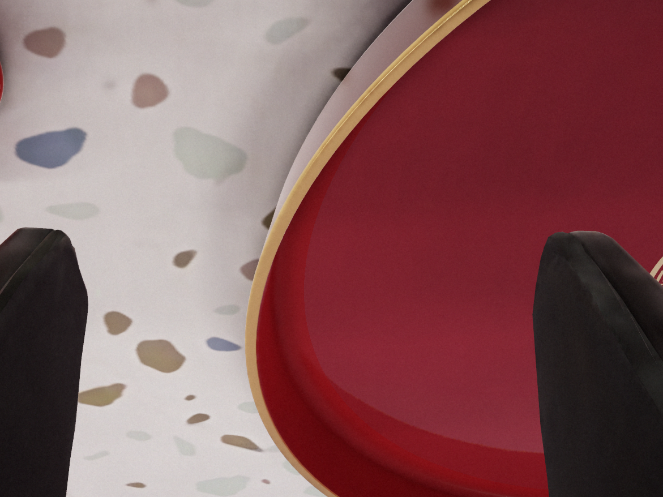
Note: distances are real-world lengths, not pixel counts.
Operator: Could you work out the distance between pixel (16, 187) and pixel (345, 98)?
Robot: ~3.6 inches
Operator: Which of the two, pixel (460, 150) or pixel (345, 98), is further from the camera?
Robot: Pixel (460, 150)
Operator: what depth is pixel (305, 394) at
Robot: ~10.9 inches
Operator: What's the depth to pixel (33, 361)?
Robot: ~3.2 inches
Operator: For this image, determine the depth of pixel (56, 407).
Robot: ~3.5 inches
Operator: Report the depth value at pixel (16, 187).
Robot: ~8.4 inches
